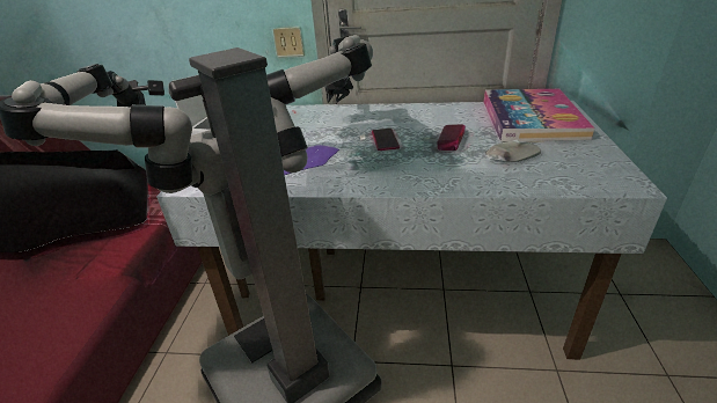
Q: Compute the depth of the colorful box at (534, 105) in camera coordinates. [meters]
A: 1.58 m
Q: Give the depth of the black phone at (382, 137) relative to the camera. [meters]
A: 1.51 m
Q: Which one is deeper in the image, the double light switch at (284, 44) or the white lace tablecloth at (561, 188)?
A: The double light switch
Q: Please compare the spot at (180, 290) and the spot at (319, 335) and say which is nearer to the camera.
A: The spot at (319, 335)
